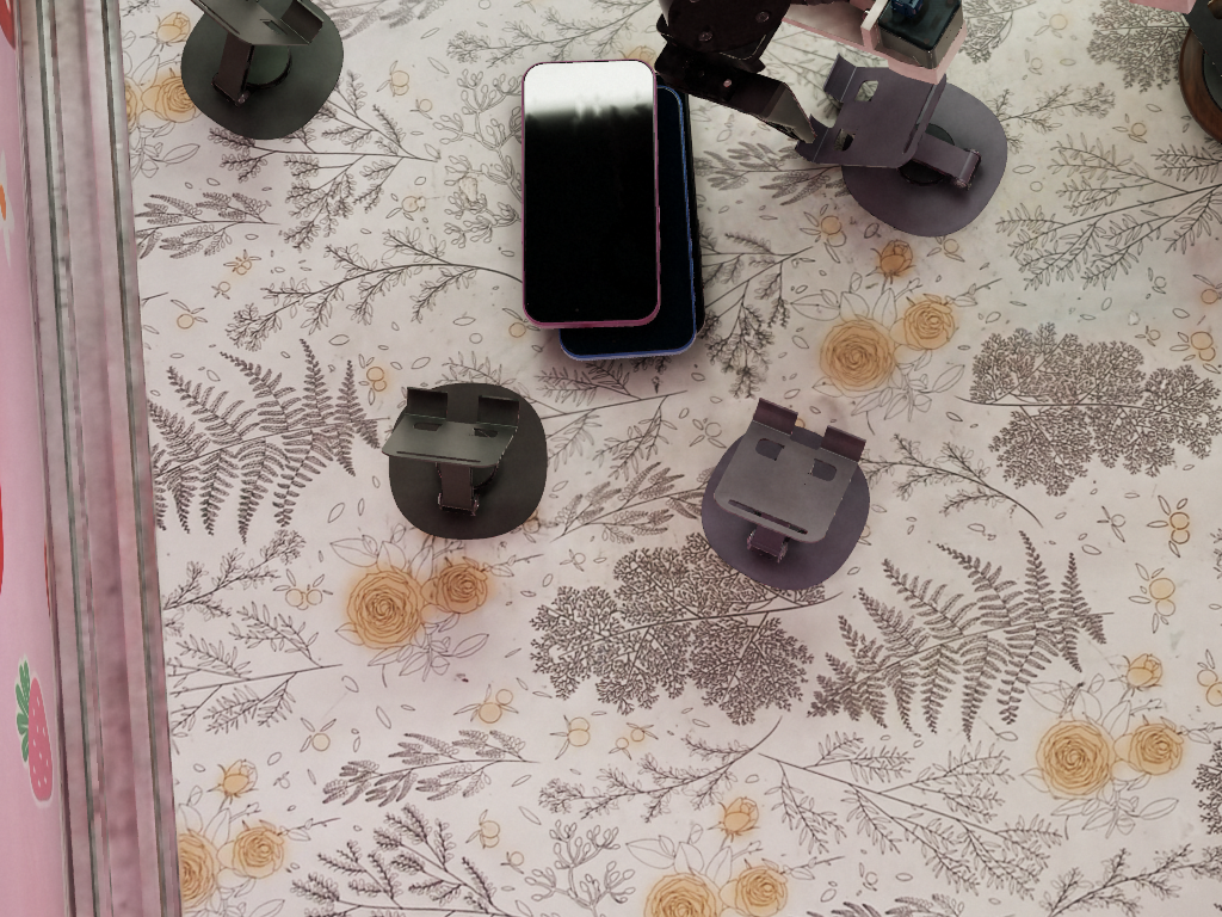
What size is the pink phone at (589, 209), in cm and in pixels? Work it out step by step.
Actual span ≈ 14.8 cm
Opposite edges: (587, 59), (592, 326)
Apparent span = √((592 - 587)² + (326 - 59)²) = 267 px
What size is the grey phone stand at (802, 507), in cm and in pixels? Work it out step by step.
Actual span ≈ 8.4 cm
Opposite edges: (713, 471), (862, 531)
Apparent span = √((862 - 713)² + (531 - 471)²) = 161 px
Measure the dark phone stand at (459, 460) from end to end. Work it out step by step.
Actual span ≈ 8.4 cm
Opposite edges: (389, 460), (547, 460)
Apparent span = 547 - 389 = 158 px
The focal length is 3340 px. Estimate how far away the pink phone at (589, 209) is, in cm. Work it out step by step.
Depth = focal length × actual span / apparent span = 3340 × 14.8 / 267 = 185.1 cm
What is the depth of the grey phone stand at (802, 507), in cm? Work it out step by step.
Depth = focal length × actual span / apparent span = 3340 × 8.4 / 161 = 174.3 cm
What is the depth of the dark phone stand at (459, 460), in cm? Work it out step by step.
Depth = focal length × actual span / apparent span = 3340 × 8.4 / 158 = 177.6 cm
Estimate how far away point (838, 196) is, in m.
1.768
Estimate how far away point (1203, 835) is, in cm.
169.8
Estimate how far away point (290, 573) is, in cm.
174.8
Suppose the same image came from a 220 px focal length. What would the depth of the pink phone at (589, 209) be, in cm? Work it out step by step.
Depth = focal length × actual span / apparent span = 220 × 14.8 / 267 = 12.2 cm
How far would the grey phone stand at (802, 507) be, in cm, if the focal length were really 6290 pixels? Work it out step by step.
Depth = focal length × actual span / apparent span = 6290 × 8.4 / 161 = 328.2 cm
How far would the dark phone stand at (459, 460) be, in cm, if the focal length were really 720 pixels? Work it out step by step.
Depth = focal length × actual span / apparent span = 720 × 8.4 / 158 = 38.3 cm
